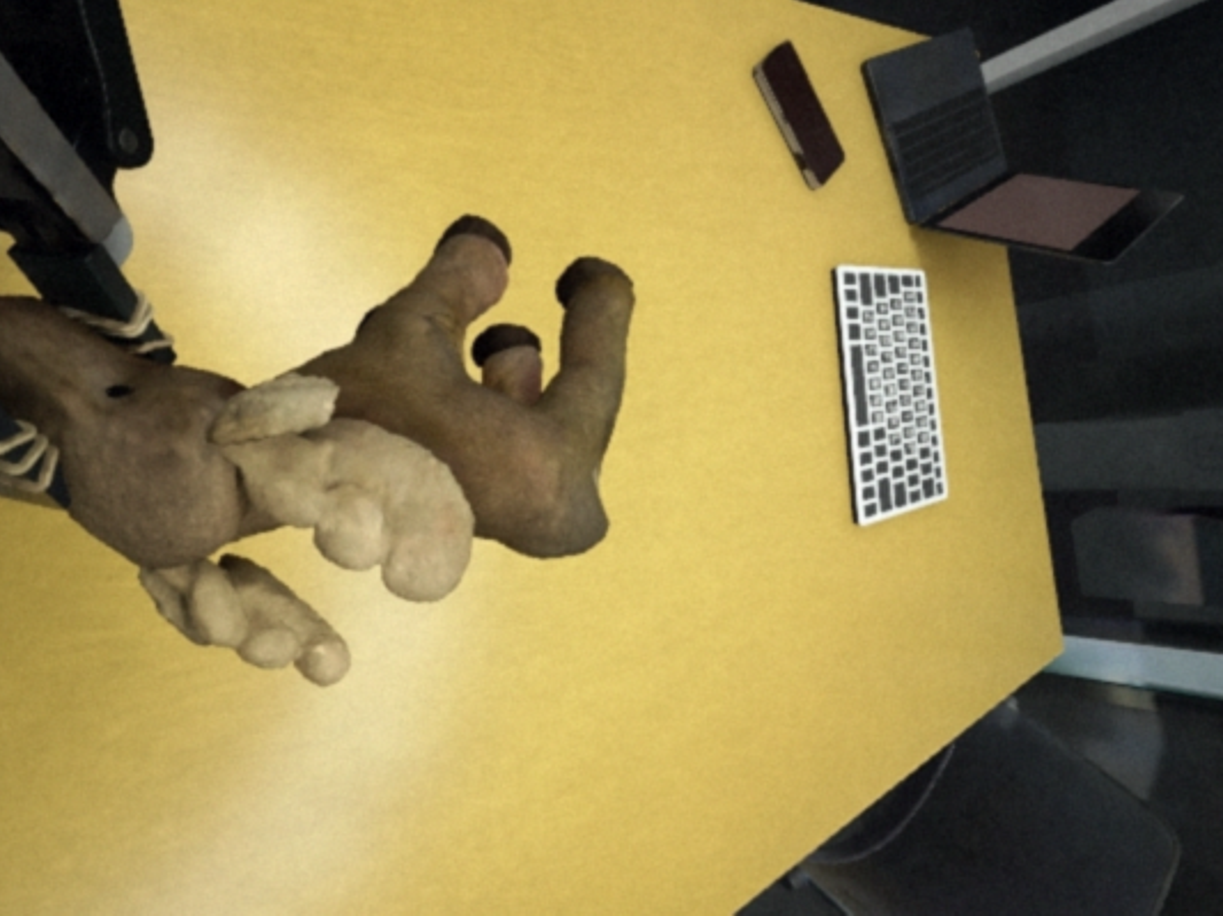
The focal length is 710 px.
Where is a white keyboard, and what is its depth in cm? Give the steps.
Location: (875, 414)
Endpoints: (878, 268), (900, 514)
Apparent span = √((900 - 878)² + (514 - 268)²) = 247 px
True span ≈ 29.6 cm
Depth = focal length × true span / apparent span = 710 × 29.6 / 247 = 85.1 cm
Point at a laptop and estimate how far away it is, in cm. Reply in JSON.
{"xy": [941, 134], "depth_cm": 96.4}
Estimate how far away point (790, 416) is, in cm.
77.5
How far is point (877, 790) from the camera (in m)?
0.824
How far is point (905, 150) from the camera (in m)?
0.911
